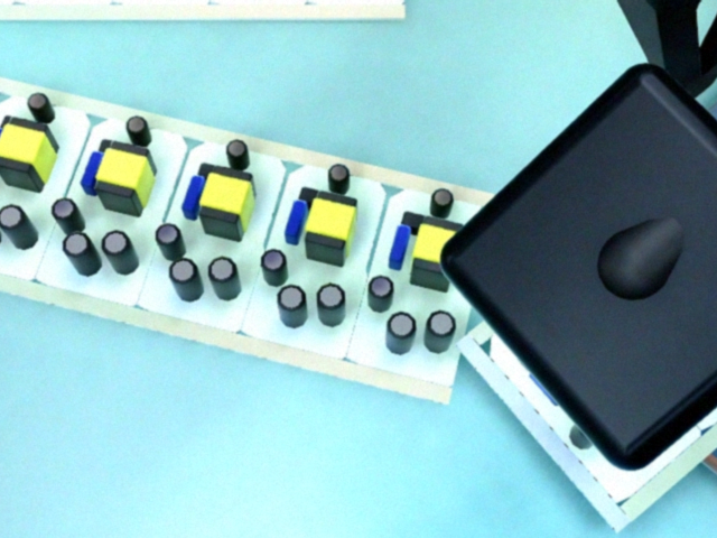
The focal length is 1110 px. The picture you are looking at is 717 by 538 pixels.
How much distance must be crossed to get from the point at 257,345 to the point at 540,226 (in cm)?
16.1

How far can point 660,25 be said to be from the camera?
22.0 centimetres

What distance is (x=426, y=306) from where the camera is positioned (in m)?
0.307

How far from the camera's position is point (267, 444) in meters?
0.296

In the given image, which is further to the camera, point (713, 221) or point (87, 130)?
point (87, 130)

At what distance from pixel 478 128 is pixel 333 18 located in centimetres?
5.7

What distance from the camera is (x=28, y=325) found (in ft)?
1.006

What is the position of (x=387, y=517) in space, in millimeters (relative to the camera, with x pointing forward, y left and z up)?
(289, -7, -65)

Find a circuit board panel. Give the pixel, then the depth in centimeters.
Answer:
[227, 205], 30.2 centimeters

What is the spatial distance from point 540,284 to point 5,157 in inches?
7.89

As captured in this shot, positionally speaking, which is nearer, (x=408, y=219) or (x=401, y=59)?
(x=408, y=219)

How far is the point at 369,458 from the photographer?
29.4 cm

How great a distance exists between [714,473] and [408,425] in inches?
3.22

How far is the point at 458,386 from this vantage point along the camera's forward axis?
0.301 m

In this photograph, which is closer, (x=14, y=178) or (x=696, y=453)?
(x=696, y=453)

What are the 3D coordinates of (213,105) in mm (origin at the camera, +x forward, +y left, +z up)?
(331, 43, 49)

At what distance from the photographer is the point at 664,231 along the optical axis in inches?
5.78

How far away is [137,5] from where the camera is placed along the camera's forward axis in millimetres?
341
